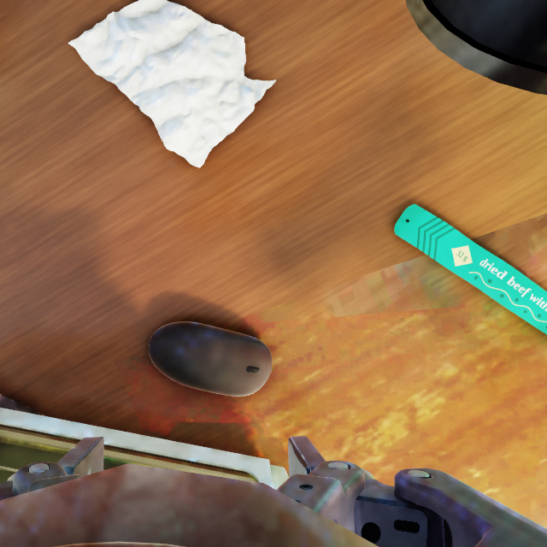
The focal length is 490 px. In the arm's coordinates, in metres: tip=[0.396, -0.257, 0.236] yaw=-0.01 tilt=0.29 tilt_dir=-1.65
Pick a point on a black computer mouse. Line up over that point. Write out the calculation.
Black computer mouse: at (188, 351)
Where the gripper would land: (214, 280)
Gap right in the image ≈ -0.023 m
Gap up in the image ≈ -0.060 m
Image right, in the arm's axes = (cos(yaw), sin(yaw)) = (cos(-0.01), sin(-0.01)) = (1.000, -0.010)
Image up, in the arm's axes = (-sin(yaw), cos(yaw)) = (0.010, 1.000)
Move = gap right × image right + gap up × image up = -0.023 × (1.000, -0.010) + (-0.060) × (0.010, 1.000) = (-0.024, -0.060) m
New position = tip + move = (0.396, -0.257) + (-0.024, -0.060) = (0.372, -0.317) m
Distance to move = √((-0.024)² + (-0.060)²) = 0.065 m
Already lined up (within 0.02 m)? 0.065 ≥ 0.02, so no
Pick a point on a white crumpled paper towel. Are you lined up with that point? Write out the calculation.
White crumpled paper towel: at (205, 55)
Where the gripper would land: (214, 280)
Gap right in the image ≈ -0.007 m
Gap up in the image ≈ 0.195 m
Image right, in the arm's axes = (cos(yaw), sin(yaw)) = (cos(-0.01), sin(-0.01)) = (1.000, -0.010)
Image up, in the arm's axes = (-sin(yaw), cos(yaw)) = (0.010, 1.000)
Move = gap right × image right + gap up × image up = -0.007 × (1.000, -0.010) + 0.195 × (0.010, 1.000) = (-0.005, 0.195) m
New position = tip + move = (0.396, -0.257) + (-0.005, 0.195) = (0.391, -0.062) m
Distance to move = √((-0.005)² + 0.195²) = 0.195 m
Lined up (within 0.02 m)? 0.195 ≥ 0.02, so no
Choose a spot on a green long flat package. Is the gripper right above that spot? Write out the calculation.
Green long flat package: at (451, 247)
Where the gripper would land: (214, 280)
Gap right in the image ≈ 0.216 m
Gap up in the image ≈ 0.033 m
Image right, in the arm's axes = (cos(yaw), sin(yaw)) = (cos(-0.01), sin(-0.01)) = (1.000, -0.010)
Image up, in the arm's axes = (-sin(yaw), cos(yaw)) = (0.010, 1.000)
Move = gap right × image right + gap up × image up = 0.216 × (1.000, -0.010) + 0.033 × (0.010, 1.000) = (0.216, 0.031) m
New position = tip + move = (0.396, -0.257) + (0.216, 0.031) = (0.612, -0.226) m
Distance to move = √(0.216² + 0.031²) = 0.218 m
Lined up (within 0.02 m)? 0.218 ≥ 0.02, so no
